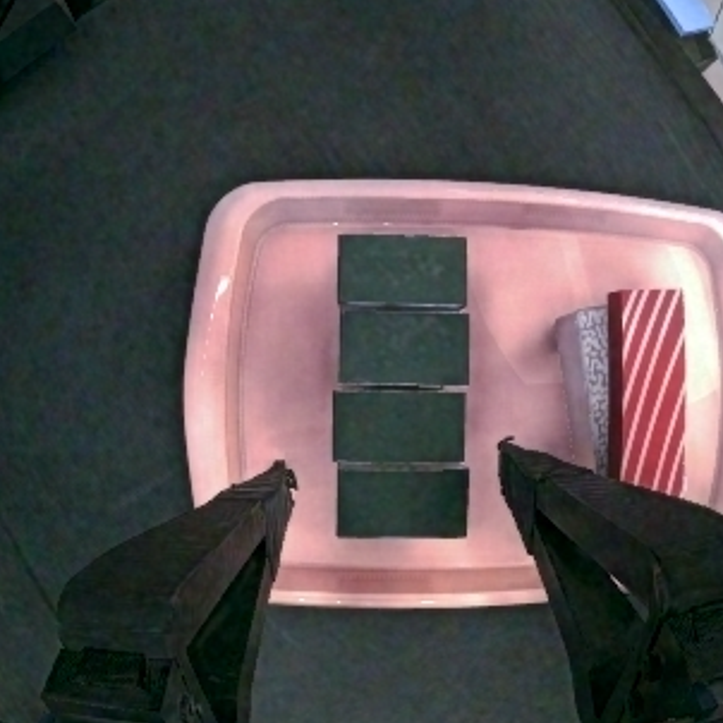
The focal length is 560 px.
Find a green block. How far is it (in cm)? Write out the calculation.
Location: (384, 357)
Endpoints: (339, 349), (468, 349)
Size in the image = 468 - 339 = 129 px
True size: about 3.7 cm
Depth = focal length * true size / size in the image = 560 * 3.7 / 129 = 16.1 cm
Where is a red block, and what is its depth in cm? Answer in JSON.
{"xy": [635, 405], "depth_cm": 16.0}
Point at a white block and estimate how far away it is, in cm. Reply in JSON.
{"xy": [580, 343], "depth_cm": 17.3}
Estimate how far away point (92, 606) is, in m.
0.070
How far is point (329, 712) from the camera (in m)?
0.194
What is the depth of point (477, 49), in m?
0.202
